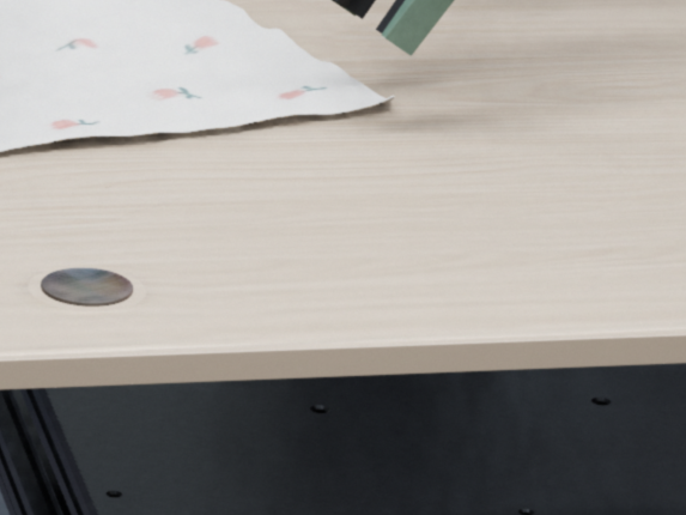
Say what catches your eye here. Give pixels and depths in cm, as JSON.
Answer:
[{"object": "white cloth", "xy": [74, 61], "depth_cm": 282.2}]

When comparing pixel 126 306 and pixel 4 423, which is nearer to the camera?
pixel 126 306

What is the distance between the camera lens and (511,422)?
10.450ft

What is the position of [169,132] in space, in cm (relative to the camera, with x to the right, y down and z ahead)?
(-9.5, -6.9, 272.4)

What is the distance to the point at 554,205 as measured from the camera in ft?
8.775

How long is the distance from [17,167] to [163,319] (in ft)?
0.709

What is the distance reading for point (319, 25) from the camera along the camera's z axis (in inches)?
114.96

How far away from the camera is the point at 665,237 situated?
264.2 centimetres

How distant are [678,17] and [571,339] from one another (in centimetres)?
51.8

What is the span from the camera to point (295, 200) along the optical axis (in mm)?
2654

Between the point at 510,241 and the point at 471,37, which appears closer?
the point at 510,241

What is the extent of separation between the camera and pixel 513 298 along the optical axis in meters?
2.547

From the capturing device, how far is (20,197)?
263.1 cm

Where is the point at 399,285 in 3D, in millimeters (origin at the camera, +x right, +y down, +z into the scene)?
(29, 14, 2553)

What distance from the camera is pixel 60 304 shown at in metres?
2.497

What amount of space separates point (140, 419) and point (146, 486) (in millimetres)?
101

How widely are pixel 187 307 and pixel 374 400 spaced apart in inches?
27.78

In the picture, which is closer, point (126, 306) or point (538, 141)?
point (126, 306)
